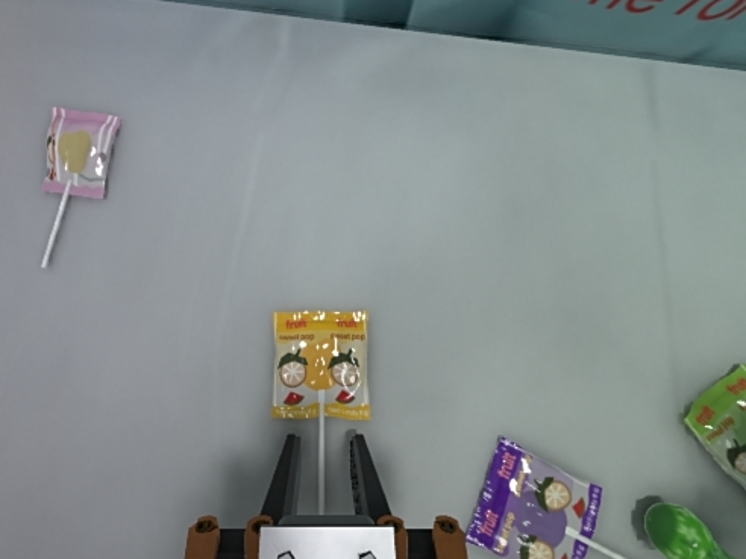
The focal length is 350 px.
**Is the gripper to the left of the green flat wrapped lollipop @ (x=724, y=421) in the image?
(a) No
(b) Yes**
(b) Yes

**How far must you still advance to be level with the green flat wrapped lollipop @ (x=724, y=421)? Answer in m.**
0.011 m

**How far forward of the tool tip is the orange flat wrapped lollipop @ (x=320, y=352), along the tool axis? Answer in m.**
0.015 m

**gripper to the pink flat wrapped lollipop @ (x=81, y=155): go left or go right?
(a) right
(b) left**
(b) left

**What's the left-right separation from the fingertips to point (x=384, y=249)?
(a) right: 0.038 m
(b) left: 0.038 m**
(a) right: 0.038 m

